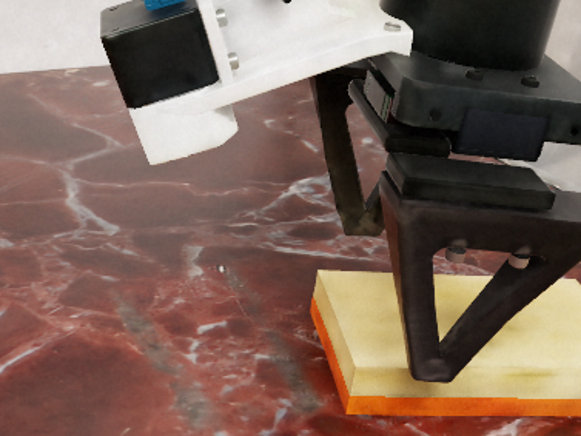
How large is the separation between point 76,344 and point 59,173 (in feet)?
0.520

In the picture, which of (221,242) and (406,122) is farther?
(221,242)

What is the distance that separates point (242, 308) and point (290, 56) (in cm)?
13.6

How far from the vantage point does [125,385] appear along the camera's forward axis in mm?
341

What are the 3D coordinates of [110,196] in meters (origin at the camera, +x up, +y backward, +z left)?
(0.011, -0.480, 0.089)

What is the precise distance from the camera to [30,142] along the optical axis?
52.8 centimetres

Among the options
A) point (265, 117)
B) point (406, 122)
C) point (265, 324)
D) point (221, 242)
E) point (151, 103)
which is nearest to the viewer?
point (406, 122)

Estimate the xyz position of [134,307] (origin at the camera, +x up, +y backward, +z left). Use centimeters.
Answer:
(-3.6, -38.9, 6.3)

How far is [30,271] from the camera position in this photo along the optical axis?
40.3 cm

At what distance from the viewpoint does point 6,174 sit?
1.597 ft

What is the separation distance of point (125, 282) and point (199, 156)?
0.152 meters

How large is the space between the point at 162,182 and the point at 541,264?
0.850ft

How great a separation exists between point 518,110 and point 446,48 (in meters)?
0.032

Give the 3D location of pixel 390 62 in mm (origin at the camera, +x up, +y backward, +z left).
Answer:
(46, -286, -30)

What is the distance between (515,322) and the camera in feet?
1.233

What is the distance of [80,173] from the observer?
0.500 meters

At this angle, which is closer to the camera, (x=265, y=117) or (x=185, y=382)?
(x=185, y=382)

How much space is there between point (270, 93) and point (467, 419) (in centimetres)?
36.1

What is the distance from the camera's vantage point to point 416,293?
0.958ft

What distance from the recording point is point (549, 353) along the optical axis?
358 mm

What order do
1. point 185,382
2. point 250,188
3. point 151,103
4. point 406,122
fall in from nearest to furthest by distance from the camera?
point 406,122 → point 151,103 → point 185,382 → point 250,188

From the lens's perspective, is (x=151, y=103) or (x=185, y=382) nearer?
(x=151, y=103)

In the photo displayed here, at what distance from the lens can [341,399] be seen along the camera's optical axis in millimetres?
348
